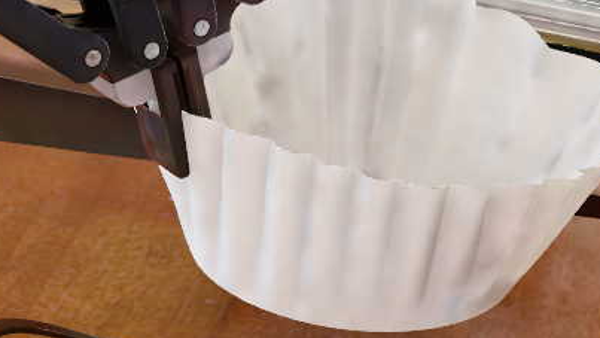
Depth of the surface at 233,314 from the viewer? The surface at 233,314 has a depth from the camera of 85.1 cm.
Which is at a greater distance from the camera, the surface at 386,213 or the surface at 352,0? In terms of distance to the camera, between the surface at 386,213 and the surface at 352,0 the larger belongs to the surface at 352,0.
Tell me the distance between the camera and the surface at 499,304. The surface at 499,304 sits 86.8 cm from the camera.
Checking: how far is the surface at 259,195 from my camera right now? From where the picture was taken, the surface at 259,195 is about 79.2 cm away.
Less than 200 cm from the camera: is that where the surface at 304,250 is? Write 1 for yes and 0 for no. 1
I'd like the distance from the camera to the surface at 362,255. The surface at 362,255 has a depth from the camera of 78.3 cm.
